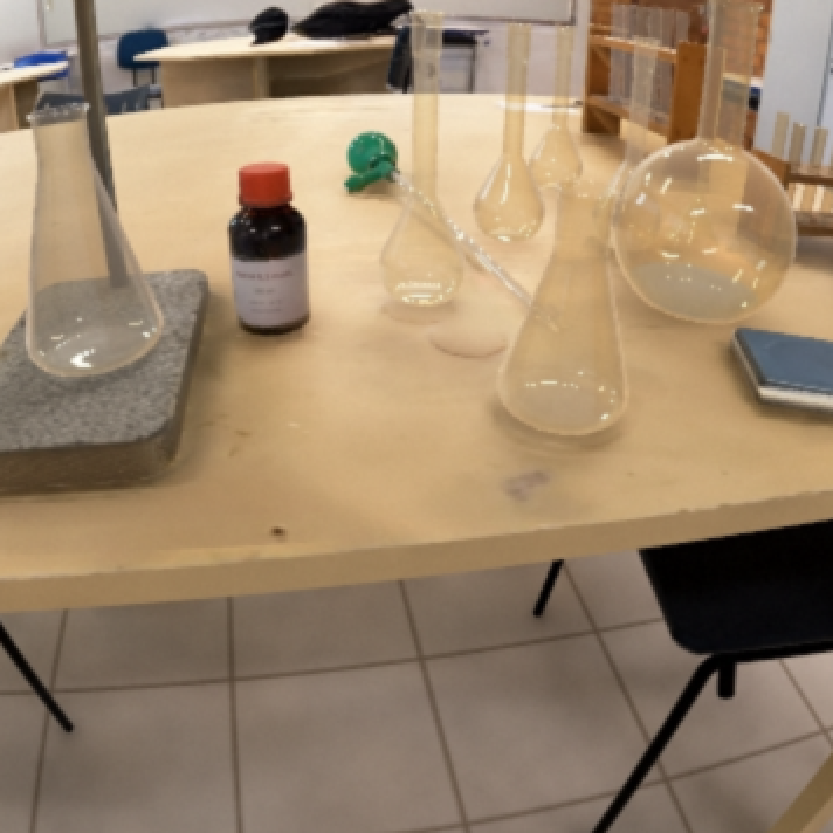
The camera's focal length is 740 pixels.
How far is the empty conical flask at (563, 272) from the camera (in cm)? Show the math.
True size: about 11.7 cm
Opposite edges: (563, 180), (563, 434)
Size in pixels = 434 - 180 = 254 px
Distance = focal length * true size / size in pixels = 740 * 11.7 / 254 = 34.1 cm
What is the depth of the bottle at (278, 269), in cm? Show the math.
True size: about 4.5 cm
Opposite edges: (232, 273), (308, 267)
Size in pixels = sqrt((308 - 232)^2 + (273 - 267)^2) = 76 px
Distance = focal length * true size / size in pixels = 740 * 4.5 / 76 = 43.8 cm
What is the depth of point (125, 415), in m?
0.33
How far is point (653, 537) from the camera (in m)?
0.31
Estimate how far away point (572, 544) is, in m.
0.30
